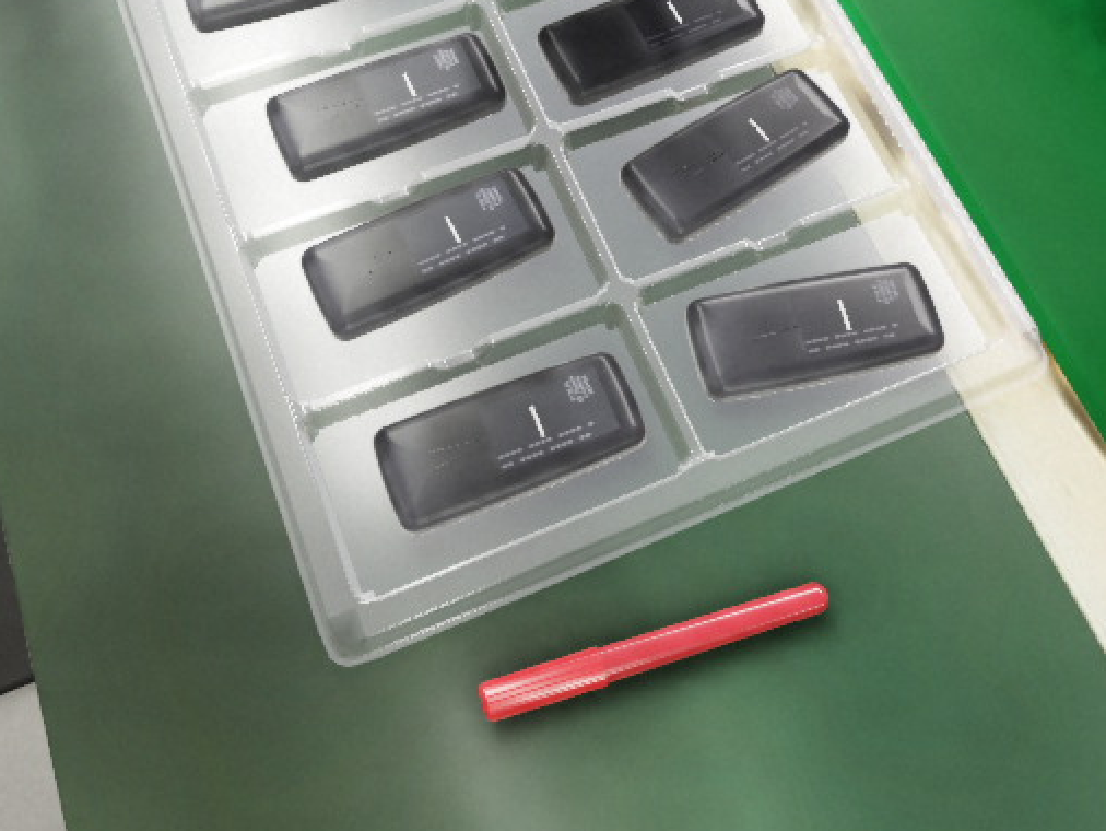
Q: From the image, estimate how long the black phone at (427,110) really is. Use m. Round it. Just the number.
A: 0.11
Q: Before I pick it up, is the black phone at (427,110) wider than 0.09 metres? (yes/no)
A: no
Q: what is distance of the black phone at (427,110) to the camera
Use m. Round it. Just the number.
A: 0.60
